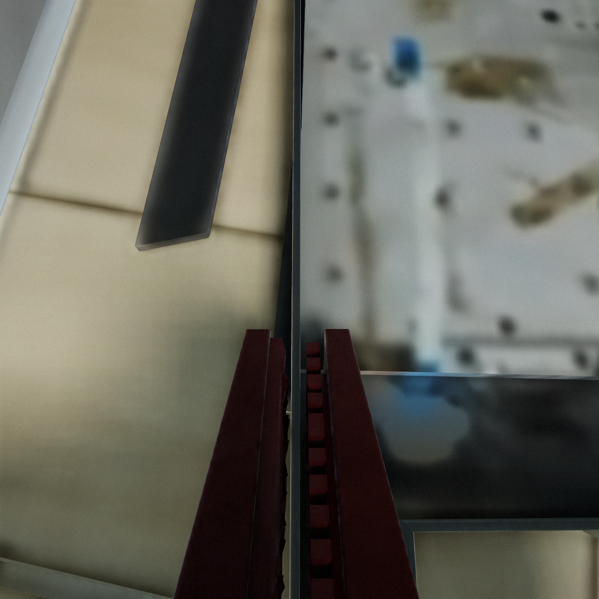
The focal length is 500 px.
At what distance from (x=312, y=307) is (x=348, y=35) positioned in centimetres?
7.0

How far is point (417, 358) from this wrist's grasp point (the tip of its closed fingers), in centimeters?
2.5

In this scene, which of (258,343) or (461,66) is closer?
(258,343)

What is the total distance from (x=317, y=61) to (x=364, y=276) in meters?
0.055

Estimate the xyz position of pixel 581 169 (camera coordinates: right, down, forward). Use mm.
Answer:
(63, -29, 113)

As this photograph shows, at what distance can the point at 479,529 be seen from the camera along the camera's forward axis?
0.283 ft

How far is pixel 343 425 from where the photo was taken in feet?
0.204

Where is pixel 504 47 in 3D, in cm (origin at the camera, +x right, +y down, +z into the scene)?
(5.0, -6.1, 12.3)

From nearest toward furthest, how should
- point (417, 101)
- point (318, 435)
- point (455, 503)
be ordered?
point (318, 435) < point (455, 503) < point (417, 101)

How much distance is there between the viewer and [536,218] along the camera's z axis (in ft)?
0.354

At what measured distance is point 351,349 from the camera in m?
0.076

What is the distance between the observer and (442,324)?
0.325ft

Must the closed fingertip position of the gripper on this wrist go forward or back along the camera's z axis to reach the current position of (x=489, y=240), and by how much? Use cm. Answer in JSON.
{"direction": "forward", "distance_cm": 2.0}

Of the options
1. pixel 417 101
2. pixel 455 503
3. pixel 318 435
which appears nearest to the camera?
pixel 318 435

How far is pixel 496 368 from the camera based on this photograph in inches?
3.81

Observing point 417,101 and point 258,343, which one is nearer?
point 258,343

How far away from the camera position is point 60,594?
111 millimetres

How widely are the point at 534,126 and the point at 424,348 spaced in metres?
0.060

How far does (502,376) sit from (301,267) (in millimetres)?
45

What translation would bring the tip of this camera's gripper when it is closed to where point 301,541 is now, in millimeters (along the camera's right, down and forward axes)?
(1, 28, 3)

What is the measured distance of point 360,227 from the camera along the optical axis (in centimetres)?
10.5

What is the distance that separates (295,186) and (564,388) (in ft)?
0.223

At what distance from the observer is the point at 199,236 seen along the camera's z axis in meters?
0.134

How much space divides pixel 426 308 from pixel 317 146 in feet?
0.140

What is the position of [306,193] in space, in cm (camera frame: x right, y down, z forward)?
(0.1, -2.2, 10.7)

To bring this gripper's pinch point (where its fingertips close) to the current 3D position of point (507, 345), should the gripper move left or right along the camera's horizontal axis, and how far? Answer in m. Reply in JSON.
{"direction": "right", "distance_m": 0.041}
